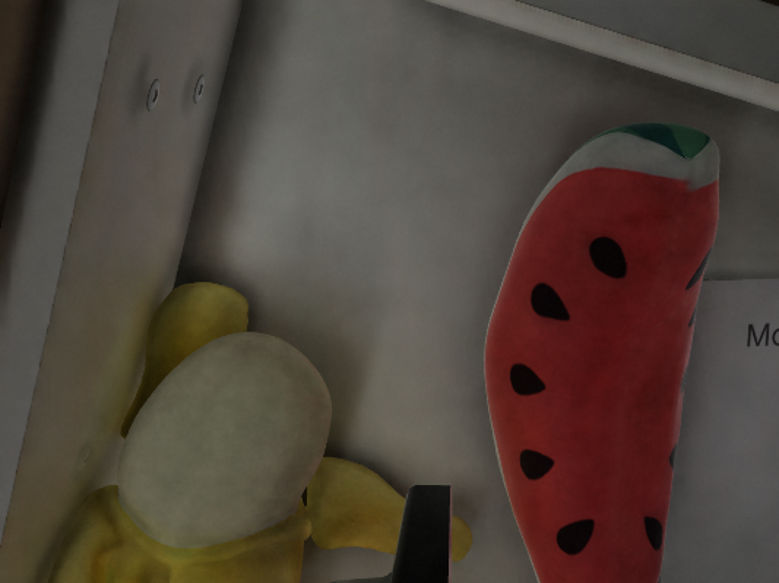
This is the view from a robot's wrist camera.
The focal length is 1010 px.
Input: Is the gripper going to be short of the watermelon plush toy near (645, 247) even after moving 6.1 inches in the direction it points? (yes/no)
Output: No
Input: How far is the surface at (668, 127) from the end effector fingertips? Answer in inches.
Output: 4 inches
